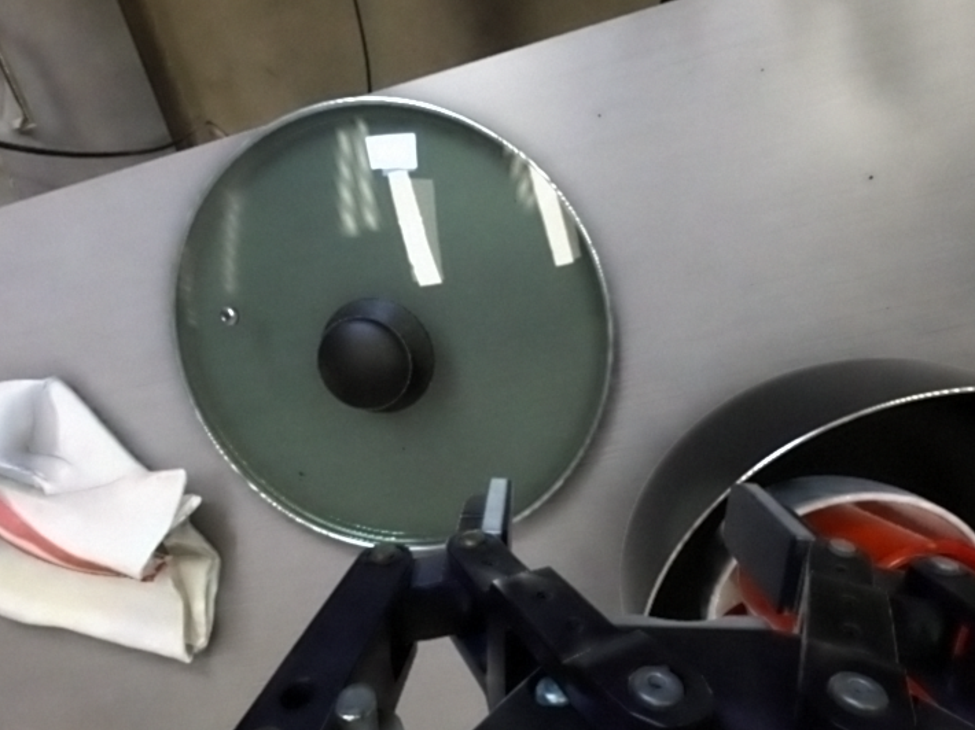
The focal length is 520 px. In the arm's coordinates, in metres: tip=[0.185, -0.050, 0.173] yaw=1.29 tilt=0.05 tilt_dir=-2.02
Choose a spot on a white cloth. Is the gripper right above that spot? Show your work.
White cloth: pixel (63, 511)
Going straight down, the gripper lands at: (589, 402)
Gap right in the picture ~ -0.283 m
Gap up in the picture ~ -0.061 m
Picture right, in the arm's axes = (cos(yaw), sin(yaw)) = (cos(1.29), sin(1.29)) = (0.277, 0.961)
Picture up, in the arm's axes = (-sin(yaw), cos(yaw)) = (-0.961, 0.277)
Move = gap right * picture right + gap up * picture up = -0.283 * (0.277, 0.961) + (-0.061) * (-0.961, 0.277) = (-0.020, -0.289) m
Target = tip + move = (0.185, -0.050) + (-0.020, -0.289) = (0.165, -0.339) m
Distance to move = sqrt((-0.020)**2 + (-0.289)**2) = 0.290 m
Lined up (within 0.02 m)? 0.290 >= 0.02, so no
